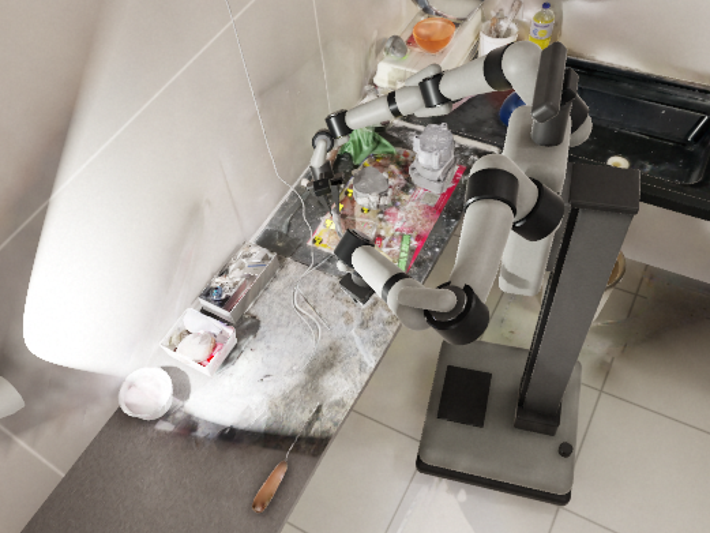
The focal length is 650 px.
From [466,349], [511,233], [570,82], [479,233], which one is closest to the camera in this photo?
[479,233]

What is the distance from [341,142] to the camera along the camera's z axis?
5.598 ft

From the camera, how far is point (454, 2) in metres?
2.135

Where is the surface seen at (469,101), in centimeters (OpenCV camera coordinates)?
(35.6, -51.4, 208.5)

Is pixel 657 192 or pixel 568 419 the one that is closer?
pixel 657 192

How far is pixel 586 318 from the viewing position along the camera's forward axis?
5.196ft

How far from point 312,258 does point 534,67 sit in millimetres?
687

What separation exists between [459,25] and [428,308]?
4.354 ft

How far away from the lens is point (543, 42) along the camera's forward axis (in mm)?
2070

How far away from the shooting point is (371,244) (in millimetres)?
1236

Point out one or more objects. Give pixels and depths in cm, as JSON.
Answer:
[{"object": "grey rounded block", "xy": [378, 190], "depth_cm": 176.4}, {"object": "green cloth", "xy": [367, 145], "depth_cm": 194.9}, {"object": "orange bowl", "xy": [436, 33], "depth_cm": 202.2}, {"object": "rectangular tray", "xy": [224, 312], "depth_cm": 159.5}]

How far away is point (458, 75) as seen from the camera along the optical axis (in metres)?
1.457

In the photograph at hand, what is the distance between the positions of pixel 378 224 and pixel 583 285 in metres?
0.553

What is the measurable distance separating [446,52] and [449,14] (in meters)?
0.173

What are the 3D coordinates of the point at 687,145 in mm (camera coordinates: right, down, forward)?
(995, -362, 2032)

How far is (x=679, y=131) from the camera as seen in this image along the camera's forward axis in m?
2.033

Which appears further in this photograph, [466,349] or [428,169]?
[466,349]

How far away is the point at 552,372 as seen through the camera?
1820 mm
